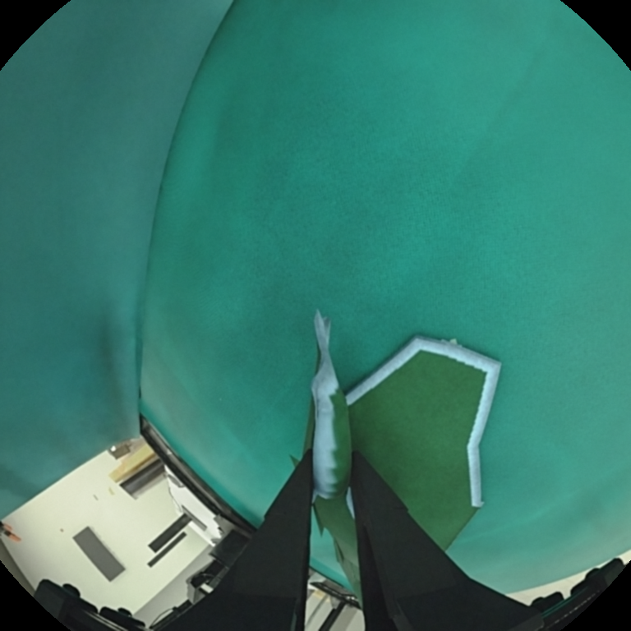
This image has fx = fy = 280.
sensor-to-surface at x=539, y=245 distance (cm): 10.5
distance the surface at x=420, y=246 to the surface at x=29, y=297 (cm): 35.6
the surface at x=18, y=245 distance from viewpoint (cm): 13.8
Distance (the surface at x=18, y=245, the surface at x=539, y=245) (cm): 38.7
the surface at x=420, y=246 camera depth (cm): 13.9
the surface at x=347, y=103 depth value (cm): 12.6
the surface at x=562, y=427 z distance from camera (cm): 12.1
